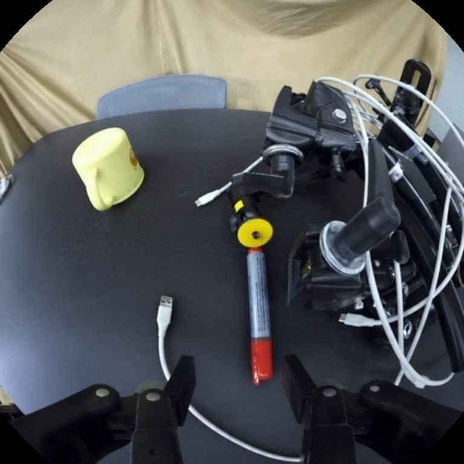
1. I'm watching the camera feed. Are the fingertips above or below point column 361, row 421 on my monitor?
above
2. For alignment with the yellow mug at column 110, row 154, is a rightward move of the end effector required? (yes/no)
no
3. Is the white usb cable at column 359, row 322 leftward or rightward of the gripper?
right
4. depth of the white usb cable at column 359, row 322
5.7 inches
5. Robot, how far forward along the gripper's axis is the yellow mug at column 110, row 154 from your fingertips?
3.5 inches
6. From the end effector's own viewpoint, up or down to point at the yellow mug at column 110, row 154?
up
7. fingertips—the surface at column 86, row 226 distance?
10.9 inches
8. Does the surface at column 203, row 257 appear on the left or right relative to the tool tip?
left
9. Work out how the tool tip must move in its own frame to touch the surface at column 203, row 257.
1.4 inches to the left / 2.7 inches up / 4.5 inches forward
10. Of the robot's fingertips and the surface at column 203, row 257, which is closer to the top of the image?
the surface at column 203, row 257
